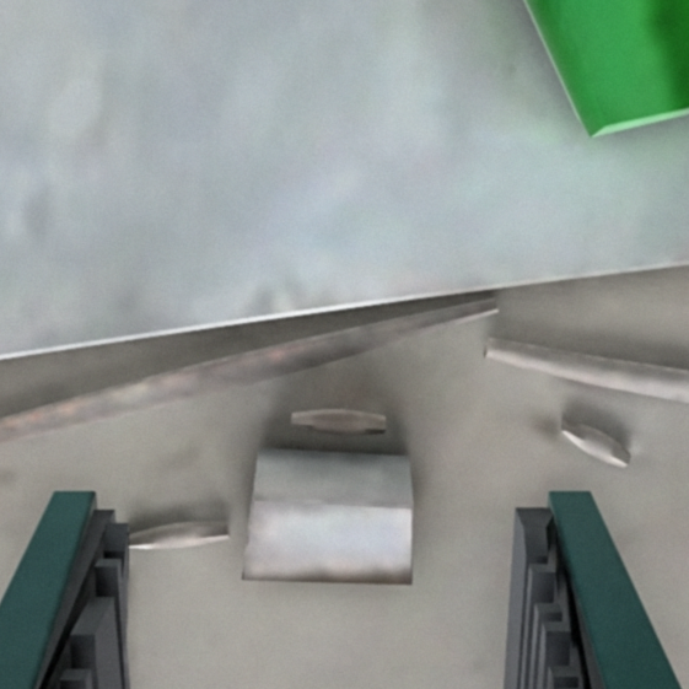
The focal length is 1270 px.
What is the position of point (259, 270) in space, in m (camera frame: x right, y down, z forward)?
(-0.008, -0.007, 0.117)

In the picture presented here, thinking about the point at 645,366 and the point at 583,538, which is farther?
the point at 645,366

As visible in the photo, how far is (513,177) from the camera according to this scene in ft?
0.370

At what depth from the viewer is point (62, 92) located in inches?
4.31

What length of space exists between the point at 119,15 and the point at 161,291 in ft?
0.084

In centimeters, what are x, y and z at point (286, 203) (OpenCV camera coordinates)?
(-0.5, -1.3, 11.4)

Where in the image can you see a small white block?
[353, 539]

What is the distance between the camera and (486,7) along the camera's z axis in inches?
4.19

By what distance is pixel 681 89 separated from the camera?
0.322 feet

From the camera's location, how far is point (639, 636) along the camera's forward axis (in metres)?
0.102

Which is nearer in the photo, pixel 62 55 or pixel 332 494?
pixel 62 55

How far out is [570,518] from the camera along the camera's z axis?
11.7 centimetres

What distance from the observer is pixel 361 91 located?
0.359 ft

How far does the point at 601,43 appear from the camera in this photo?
0.317 feet

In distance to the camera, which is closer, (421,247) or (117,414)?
(421,247)
